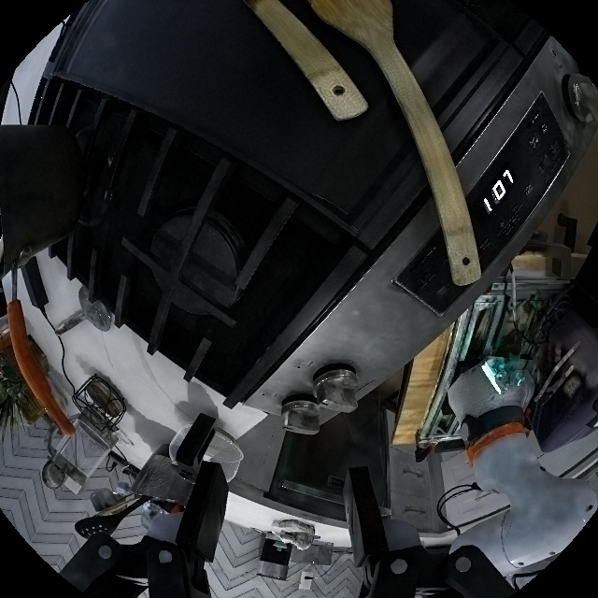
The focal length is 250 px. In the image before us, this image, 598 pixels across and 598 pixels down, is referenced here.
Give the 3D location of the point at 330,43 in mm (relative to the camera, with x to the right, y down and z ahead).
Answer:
(23, -184, 113)

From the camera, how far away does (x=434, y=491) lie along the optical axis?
3.436ft

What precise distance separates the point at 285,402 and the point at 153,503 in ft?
1.741

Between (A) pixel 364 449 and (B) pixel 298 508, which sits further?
(A) pixel 364 449

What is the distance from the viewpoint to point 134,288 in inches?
12.01

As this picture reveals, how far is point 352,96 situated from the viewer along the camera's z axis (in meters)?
0.126

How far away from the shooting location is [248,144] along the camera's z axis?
161 mm

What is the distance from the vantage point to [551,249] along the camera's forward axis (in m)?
0.277

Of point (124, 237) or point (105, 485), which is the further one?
point (105, 485)

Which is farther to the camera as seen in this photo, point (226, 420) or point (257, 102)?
point (226, 420)

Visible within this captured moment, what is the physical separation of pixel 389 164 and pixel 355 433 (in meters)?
1.246

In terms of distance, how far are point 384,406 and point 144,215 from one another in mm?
1744

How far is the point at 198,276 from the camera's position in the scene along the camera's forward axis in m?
0.248

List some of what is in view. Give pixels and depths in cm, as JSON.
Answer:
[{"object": "wooden flat spatula", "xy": [362, 25], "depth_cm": 9.6}, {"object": "dark small pot", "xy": [27, 219], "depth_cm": 12.4}, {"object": "black power adapter", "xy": [31, 281], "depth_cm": 30.3}, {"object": "stove grate", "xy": [208, 198], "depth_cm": 17.8}, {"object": "wooden spoon", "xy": [334, 79], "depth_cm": 12.2}]

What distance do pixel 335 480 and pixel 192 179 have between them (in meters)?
1.082

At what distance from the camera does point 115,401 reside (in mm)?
408

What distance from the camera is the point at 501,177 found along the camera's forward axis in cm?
15.0

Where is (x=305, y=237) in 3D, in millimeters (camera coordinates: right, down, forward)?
(6, -59, 236)
